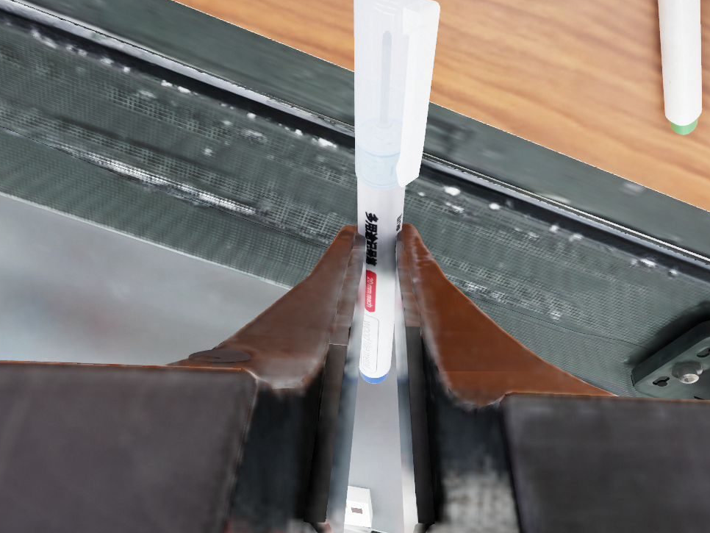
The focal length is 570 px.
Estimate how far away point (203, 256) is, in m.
0.334
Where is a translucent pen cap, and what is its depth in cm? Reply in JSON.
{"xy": [387, 28], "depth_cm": 9.2}
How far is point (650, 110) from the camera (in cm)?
23.9
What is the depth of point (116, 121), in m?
0.272
